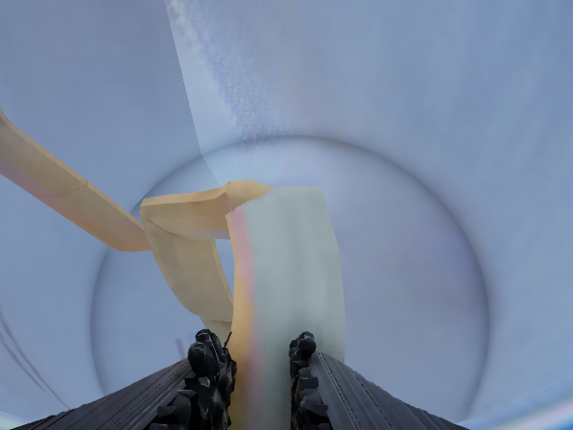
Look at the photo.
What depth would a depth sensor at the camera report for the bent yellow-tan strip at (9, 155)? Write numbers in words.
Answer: twenty-four centimetres
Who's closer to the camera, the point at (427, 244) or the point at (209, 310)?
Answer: the point at (209, 310)
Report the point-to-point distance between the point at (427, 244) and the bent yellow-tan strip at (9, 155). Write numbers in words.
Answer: thirty-four centimetres
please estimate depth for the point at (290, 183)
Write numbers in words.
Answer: fifty-four centimetres
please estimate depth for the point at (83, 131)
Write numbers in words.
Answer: forty-three centimetres
